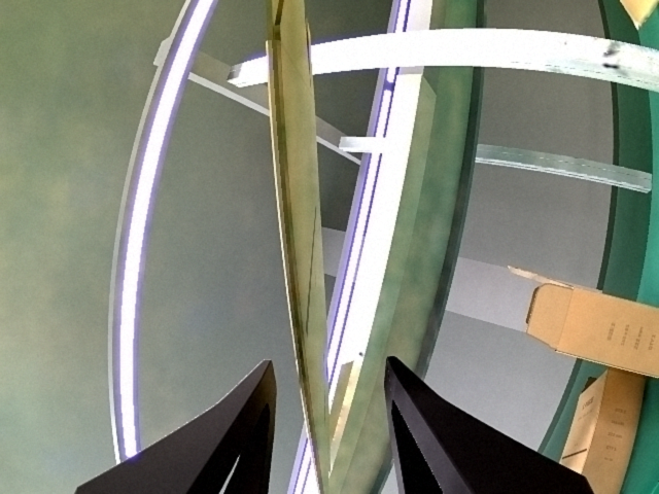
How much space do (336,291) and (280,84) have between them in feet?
3.66

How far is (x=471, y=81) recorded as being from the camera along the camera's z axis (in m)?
0.73

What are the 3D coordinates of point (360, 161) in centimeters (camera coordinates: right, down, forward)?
(11.2, -30.7, 114.1)

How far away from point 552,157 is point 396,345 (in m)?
0.58

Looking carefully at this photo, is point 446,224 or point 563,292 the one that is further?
point 446,224

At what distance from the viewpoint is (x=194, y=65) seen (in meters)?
0.57

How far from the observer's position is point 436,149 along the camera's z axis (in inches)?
22.85

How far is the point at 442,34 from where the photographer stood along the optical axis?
367 millimetres

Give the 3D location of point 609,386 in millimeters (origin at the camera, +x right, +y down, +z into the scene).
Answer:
(477, 238, 379)

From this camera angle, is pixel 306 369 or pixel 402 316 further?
pixel 402 316

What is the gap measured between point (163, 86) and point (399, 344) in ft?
2.22

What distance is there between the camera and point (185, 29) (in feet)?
1.64

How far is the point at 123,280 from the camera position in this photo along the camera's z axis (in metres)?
0.53

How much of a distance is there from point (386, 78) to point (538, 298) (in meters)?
1.03

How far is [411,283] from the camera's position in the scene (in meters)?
0.60

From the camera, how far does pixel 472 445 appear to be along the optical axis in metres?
0.05

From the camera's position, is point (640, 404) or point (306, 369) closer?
point (306, 369)

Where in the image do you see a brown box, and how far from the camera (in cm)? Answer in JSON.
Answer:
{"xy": [617, 324], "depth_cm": 29.4}

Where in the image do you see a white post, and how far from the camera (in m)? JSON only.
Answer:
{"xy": [558, 50], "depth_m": 0.277}
